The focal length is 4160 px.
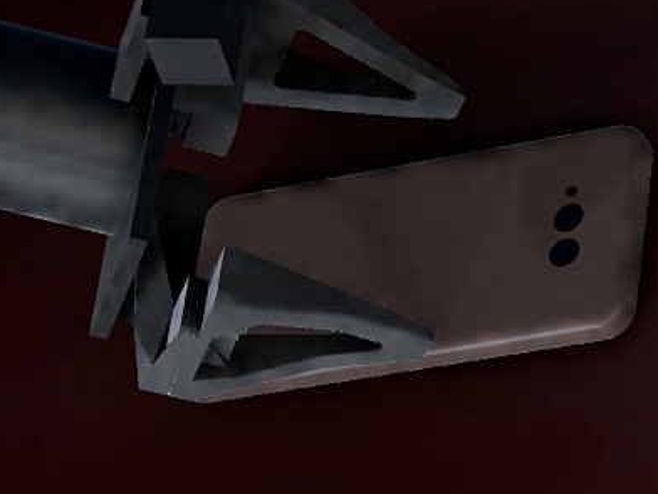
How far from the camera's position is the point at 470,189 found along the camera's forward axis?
1345 millimetres

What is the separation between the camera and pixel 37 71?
4.183 ft

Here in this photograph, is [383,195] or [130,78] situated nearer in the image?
[130,78]

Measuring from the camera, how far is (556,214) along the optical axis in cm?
132.1

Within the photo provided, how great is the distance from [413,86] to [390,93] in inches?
0.49

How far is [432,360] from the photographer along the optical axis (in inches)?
52.01

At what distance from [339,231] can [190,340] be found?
0.371 ft

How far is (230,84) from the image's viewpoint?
1.23 meters

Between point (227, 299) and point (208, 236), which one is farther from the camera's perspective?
point (208, 236)

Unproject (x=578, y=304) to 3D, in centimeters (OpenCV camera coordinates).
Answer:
(7.8, 1.8, 129.7)

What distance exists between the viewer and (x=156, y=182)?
1261 millimetres

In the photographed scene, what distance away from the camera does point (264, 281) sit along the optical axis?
1.25 m

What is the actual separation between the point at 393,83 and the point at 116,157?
0.374 ft

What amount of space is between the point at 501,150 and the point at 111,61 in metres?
0.14

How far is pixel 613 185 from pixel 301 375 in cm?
11.9

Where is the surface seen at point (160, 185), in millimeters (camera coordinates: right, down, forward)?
(-53, -19, 1314)

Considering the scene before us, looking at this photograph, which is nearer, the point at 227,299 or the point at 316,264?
the point at 227,299

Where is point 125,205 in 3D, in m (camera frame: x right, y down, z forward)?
(-0.063, -0.013, 1.282)

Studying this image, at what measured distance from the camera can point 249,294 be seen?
125.0 centimetres

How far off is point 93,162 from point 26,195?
2.5 cm

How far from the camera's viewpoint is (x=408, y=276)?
4.390 feet
